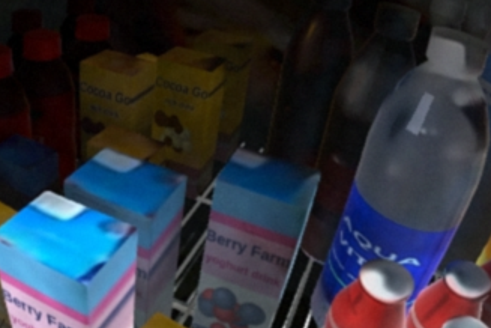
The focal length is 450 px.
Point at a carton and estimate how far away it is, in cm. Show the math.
Location: (239, 274)
Edge pixels: (207, 236), (294, 262)
Apparent span = √((294 − 207)² + (262 − 236)²) = 91 px
Real span ≈ 4.7 cm
Distance = focal length × real span ÷ apparent span = 450 × 4.7 ÷ 91 = 23.2 cm
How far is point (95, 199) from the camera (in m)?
0.20
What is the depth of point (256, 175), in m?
0.22
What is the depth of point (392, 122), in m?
0.20
